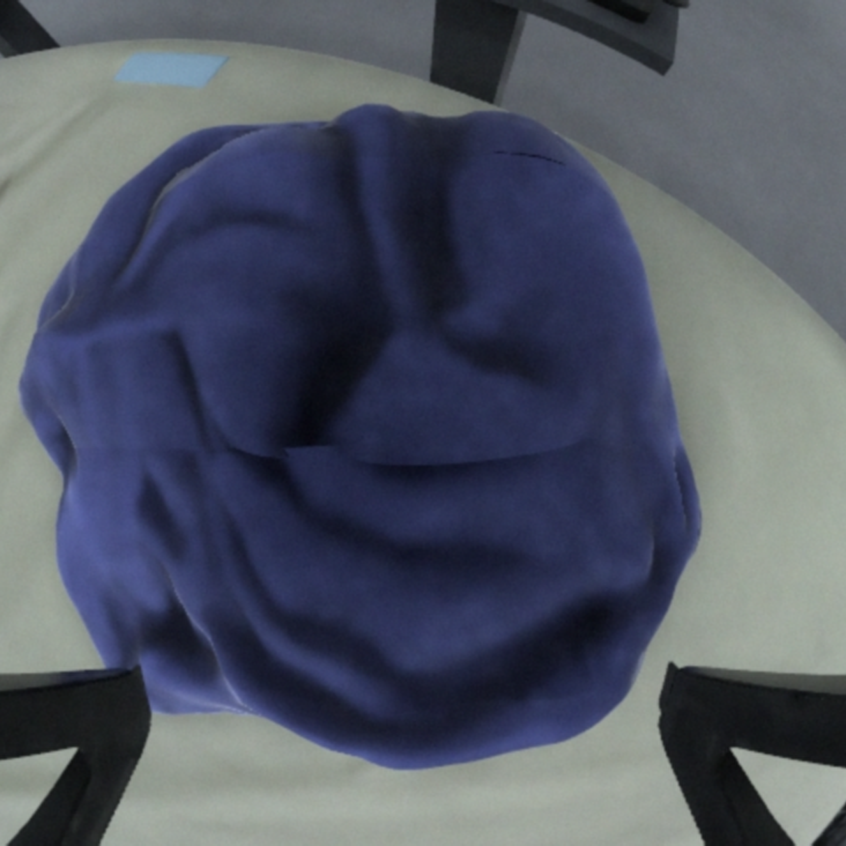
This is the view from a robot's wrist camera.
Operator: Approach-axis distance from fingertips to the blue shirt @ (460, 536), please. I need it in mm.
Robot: 22 millimeters
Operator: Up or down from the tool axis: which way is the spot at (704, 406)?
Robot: Up
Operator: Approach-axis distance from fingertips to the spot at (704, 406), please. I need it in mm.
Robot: 94 millimeters
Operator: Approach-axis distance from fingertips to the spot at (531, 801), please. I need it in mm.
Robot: 94 millimeters
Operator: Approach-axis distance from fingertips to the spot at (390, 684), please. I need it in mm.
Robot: 26 millimeters
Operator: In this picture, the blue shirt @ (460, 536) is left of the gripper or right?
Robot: Right
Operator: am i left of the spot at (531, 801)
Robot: Yes
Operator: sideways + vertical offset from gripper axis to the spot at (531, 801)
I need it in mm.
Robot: 63 millimeters right, then 130 millimeters down
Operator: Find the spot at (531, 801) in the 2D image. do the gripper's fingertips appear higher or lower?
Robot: Higher
